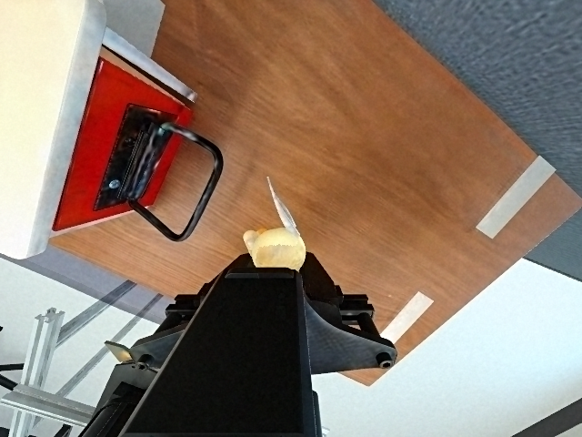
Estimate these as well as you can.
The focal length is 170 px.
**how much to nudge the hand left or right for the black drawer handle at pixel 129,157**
It comes to 11 centimetres to the left.

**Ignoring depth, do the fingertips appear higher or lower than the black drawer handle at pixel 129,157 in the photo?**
The fingertips are lower in the photo.

